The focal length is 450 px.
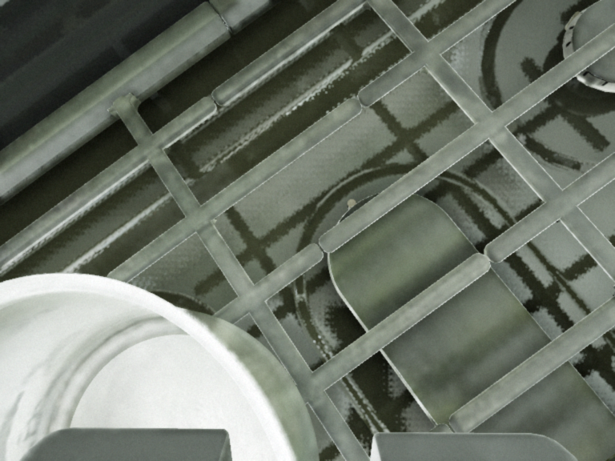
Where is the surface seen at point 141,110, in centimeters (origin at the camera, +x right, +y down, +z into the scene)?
(-10.6, -7.6, 28.6)

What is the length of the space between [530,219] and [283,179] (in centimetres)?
15.1

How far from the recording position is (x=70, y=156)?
0.287 metres

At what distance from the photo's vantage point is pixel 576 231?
8.21 inches

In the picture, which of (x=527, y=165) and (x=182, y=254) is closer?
(x=527, y=165)

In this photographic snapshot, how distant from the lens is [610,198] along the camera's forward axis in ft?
0.883

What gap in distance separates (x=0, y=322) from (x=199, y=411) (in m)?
0.087

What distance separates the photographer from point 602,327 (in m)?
0.199

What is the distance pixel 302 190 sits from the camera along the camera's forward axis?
0.966 feet

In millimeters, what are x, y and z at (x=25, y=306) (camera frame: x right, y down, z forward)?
(-94, 25, 149)

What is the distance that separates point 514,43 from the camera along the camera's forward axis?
11.37 inches

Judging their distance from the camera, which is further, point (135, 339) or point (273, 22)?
point (273, 22)

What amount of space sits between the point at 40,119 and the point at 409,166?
0.759 feet

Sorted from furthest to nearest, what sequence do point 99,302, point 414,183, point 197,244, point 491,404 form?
1. point 197,244
2. point 414,183
3. point 491,404
4. point 99,302

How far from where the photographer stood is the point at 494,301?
0.777 ft

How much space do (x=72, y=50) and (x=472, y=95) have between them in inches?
8.67

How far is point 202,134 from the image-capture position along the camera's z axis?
0.948 feet
